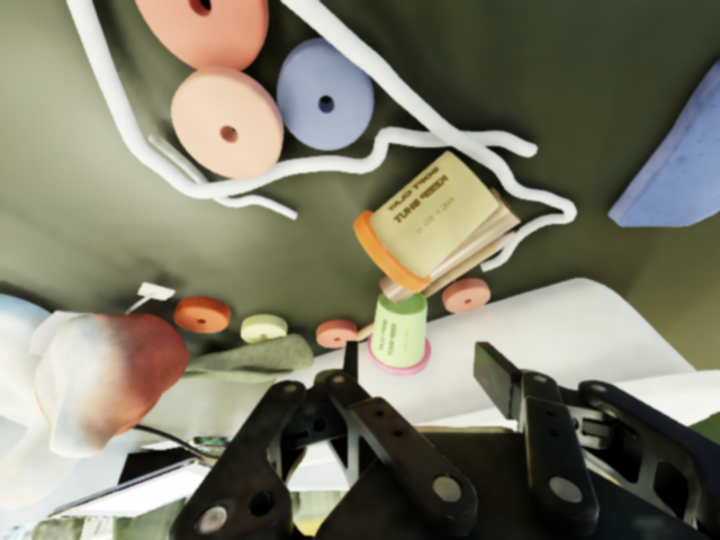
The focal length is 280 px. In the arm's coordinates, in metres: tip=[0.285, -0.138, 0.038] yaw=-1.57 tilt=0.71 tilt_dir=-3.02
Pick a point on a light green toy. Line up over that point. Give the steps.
Light green toy: at (398, 350)
Where the gripper would land: (400, 297)
Offset right in the image ≈ -0.002 m
Offset up in the image ≈ -0.035 m
Image right, in the arm's axes = (cos(yaw), sin(yaw)) = (cos(-1.57), sin(-1.57)) = (0.001, -1.000)
Image up, in the arm's axes = (-sin(yaw), cos(yaw)) = (1.000, 0.001)
Move = offset right * image right + offset up * image up = -0.002 * (0.001, -1.000) + (-0.035) * (1.000, 0.001) = (-0.035, 0.002) m
Goal = tip + move = (0.285, -0.138) + (-0.035, 0.002) = (0.250, -0.136) m
Length of the move = sqrt((-0.035)^2 + 0.002^2) = 0.035 m
Lined up already (within 0.02 m)? 0.035 >= 0.02, so no
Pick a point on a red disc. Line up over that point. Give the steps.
Red disc: at (336, 327)
Where the gripper would land: (400, 297)
Offset right in the image ≈ -0.046 m
Offset up in the image ≈ -0.060 m
Image right, in the arm's axes = (cos(yaw), sin(yaw)) = (cos(-1.57), sin(-1.57)) = (0.001, -1.000)
Image up, in the arm's axes = (-sin(yaw), cos(yaw)) = (1.000, 0.001)
Move = offset right * image right + offset up * image up = -0.046 * (0.001, -1.000) + (-0.060) * (1.000, 0.001) = (-0.060, 0.046) m
Goal = tip + move = (0.285, -0.138) + (-0.060, 0.046) = (0.225, -0.092) m
Length of the move = sqrt((-0.060)^2 + 0.046^2) = 0.076 m
Lined up already (within 0.02 m)? 0.076 >= 0.02, so no
